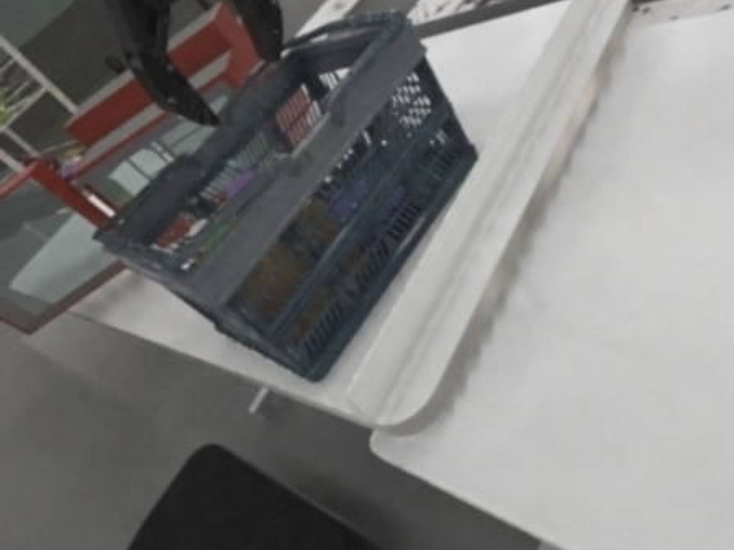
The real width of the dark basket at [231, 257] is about 30.5 cm.
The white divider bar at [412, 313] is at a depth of 41.7 cm.
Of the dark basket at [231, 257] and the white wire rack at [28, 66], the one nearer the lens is the dark basket.
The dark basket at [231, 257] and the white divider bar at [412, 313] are 14.5 cm apart.
